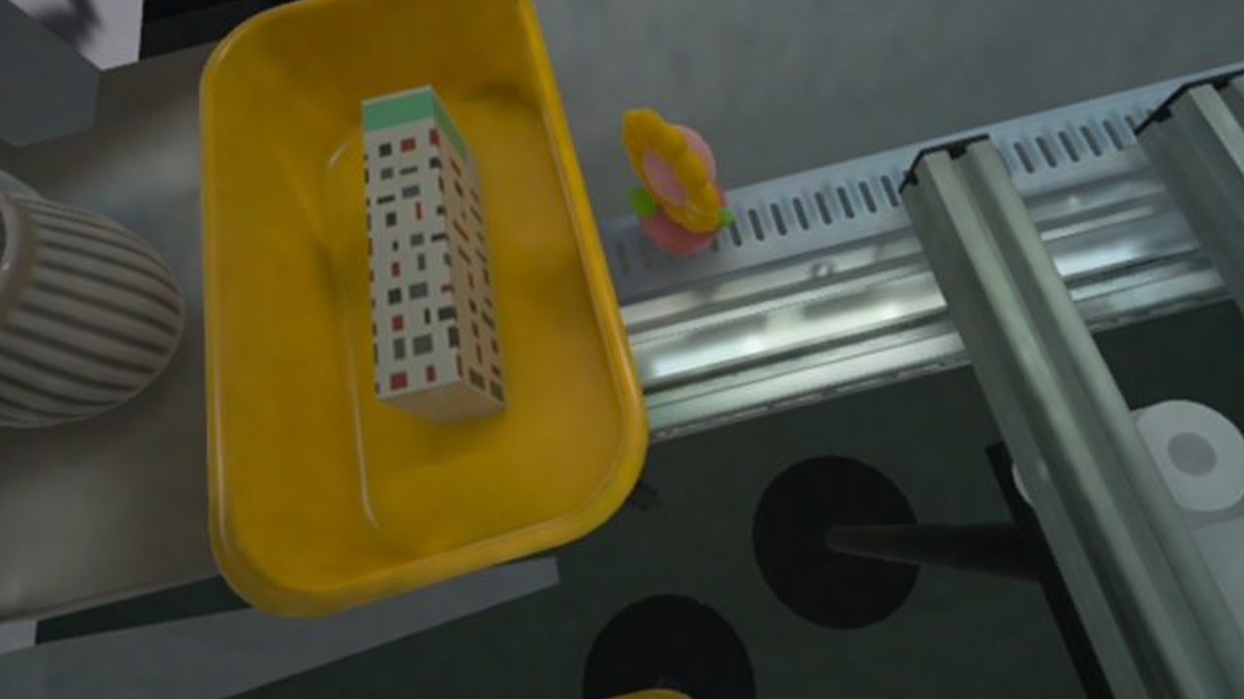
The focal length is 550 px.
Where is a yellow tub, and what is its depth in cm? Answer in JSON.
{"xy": [313, 453], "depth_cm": 21.2}
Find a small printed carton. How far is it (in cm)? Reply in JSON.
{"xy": [414, 278], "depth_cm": 20.3}
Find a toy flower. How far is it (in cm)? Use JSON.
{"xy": [700, 213], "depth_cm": 21.0}
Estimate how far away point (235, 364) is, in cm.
19.1
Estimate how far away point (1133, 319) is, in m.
0.251
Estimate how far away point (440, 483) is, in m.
0.229
